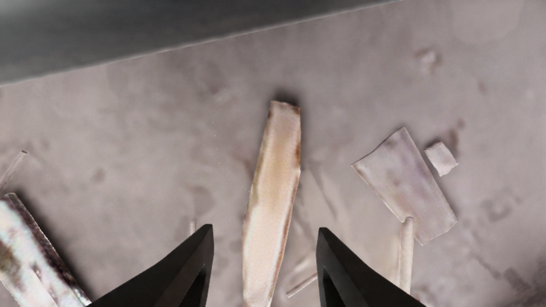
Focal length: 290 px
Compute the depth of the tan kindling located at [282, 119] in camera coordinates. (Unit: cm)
Approx. 14.7 centimetres
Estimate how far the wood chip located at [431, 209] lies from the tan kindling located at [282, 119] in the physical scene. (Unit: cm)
Approx. 9.1 centimetres
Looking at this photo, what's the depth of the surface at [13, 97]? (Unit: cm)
Approx. 14.9 centimetres
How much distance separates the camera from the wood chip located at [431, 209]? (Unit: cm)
Approx. 15.3 centimetres
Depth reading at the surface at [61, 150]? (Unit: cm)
Approx. 15.1 centimetres
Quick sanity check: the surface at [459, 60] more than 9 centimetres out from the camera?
Yes
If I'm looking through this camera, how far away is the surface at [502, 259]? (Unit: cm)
Approx. 15.8 centimetres
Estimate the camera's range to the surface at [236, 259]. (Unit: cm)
Approx. 15.4 centimetres
